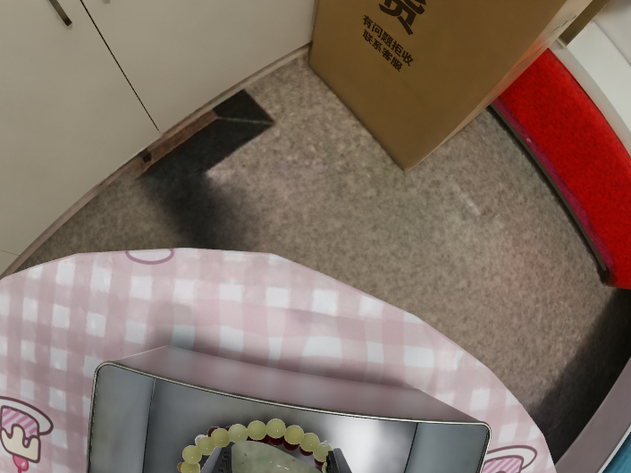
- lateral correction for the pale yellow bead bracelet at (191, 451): left
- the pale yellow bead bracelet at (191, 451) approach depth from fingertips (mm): 13
